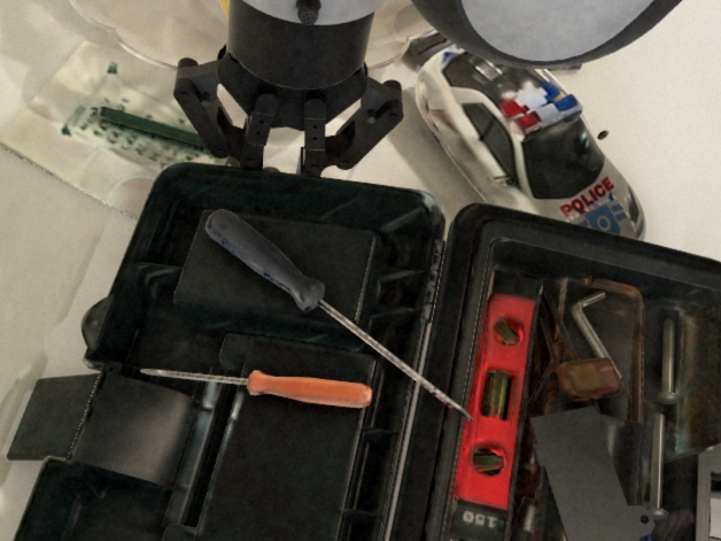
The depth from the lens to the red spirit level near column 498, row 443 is 44 cm.
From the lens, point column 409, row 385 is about 44 cm away.
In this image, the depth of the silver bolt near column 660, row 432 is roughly 46 cm.
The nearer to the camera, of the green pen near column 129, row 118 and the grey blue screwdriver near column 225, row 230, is the grey blue screwdriver.
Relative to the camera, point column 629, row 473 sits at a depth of 40 cm.
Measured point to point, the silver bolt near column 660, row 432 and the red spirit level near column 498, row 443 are 9 cm apart.
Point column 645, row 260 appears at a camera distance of 48 cm.
